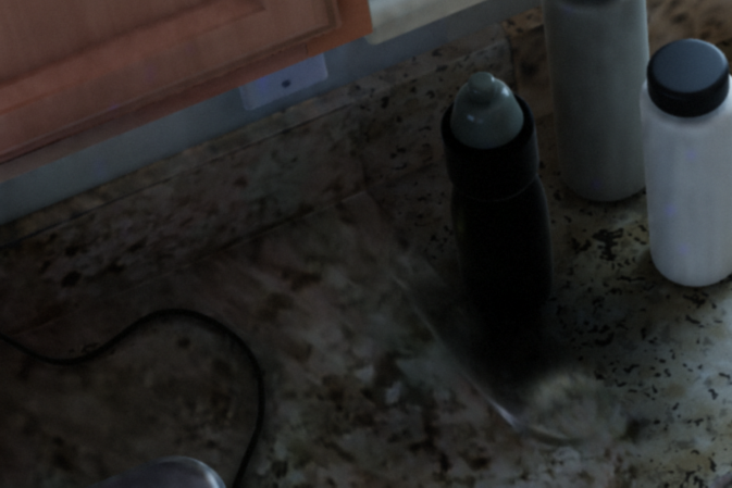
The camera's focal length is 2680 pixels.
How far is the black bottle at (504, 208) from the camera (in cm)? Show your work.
Real size ≈ 7.1 cm
Edges: (450, 216), (546, 202)
Size in the image = √((546 - 450)² + (216 - 202)²) = 97 px
Distance = focal length × real size / size in the image = 2680 × 7.1 / 97 = 196.2 cm
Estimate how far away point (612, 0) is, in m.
1.92
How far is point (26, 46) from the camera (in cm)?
145.7
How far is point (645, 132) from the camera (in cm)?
191.3
